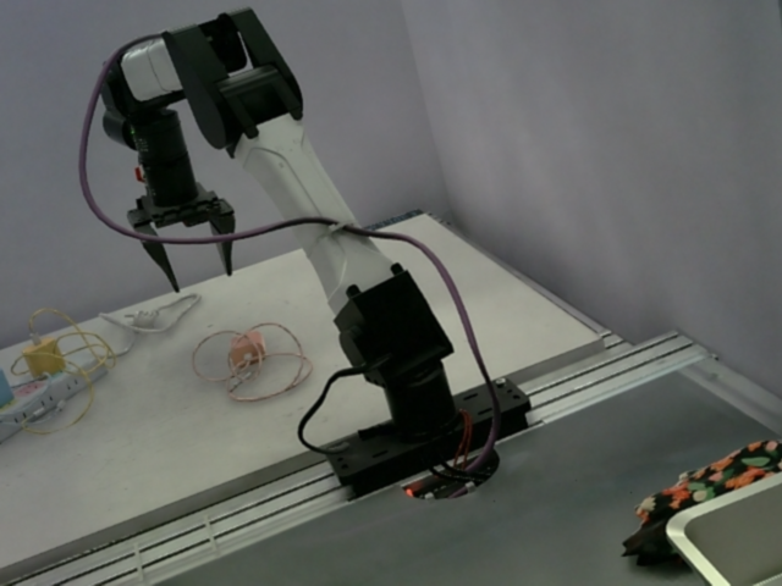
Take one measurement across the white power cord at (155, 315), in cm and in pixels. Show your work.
Physical span ≈ 12.5 cm
Opposite edges: (123, 329), (201, 296)
Apparent span = √((201 − 123)² + (329 − 296)²) = 85 px
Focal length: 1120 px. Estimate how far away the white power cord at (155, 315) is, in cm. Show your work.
Depth = focal length × physical span / apparent span = 1120 × 12.5 / 85 = 164.7 cm
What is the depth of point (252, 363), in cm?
141.3
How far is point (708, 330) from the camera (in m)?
1.140
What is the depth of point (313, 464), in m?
1.174
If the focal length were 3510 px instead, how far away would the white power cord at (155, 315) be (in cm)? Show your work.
Depth = focal length × physical span / apparent span = 3510 × 12.5 / 85 = 516.2 cm
